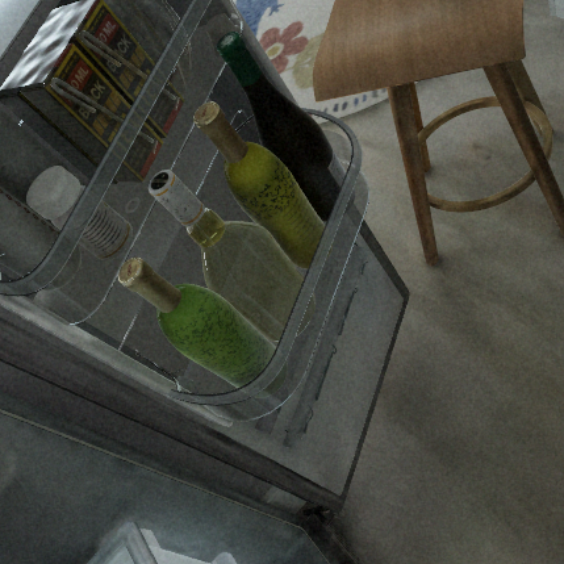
Input: Along the viewing direction, how far away is the tea carton at (92, 13)? (in mm) Reply in plain English.
Output: The photo places the tea carton at (92, 13) at a depth of 513 millimeters.
Input: For the surface at (120, 82) and the wooden stool at (379, 20), which is farther from the camera? Reply in plain English.
Output: Between the surface at (120, 82) and the wooden stool at (379, 20), the greater distance from the camera belongs to the wooden stool at (379, 20).
Input: What's the as-the-crow-flies distance from the surface at (120, 82) to the wooden stool at (379, 20)? (in mm) Reply in plain English.
Output: Measured point to point, the surface at (120, 82) and the wooden stool at (379, 20) are 644 millimeters apart.
Input: which of the surface at (229, 450) and the green bottle at (237, 351) does the camera see from farther away
Reply in plain English.
Output: Comparing the surface at (229, 450) with the green bottle at (237, 351), the object at greater depth is the surface at (229, 450).
Input: Checking: how far is the surface at (412, 476) from my camera right now? (in mm) Reply in plain English.
Output: Seen from the camera, the surface at (412, 476) lies at a depth of 1208 millimeters.
Input: Is the distance from the camera to the surface at (292, 542) greater than the distance to the surface at (488, 183)?
Output: No.
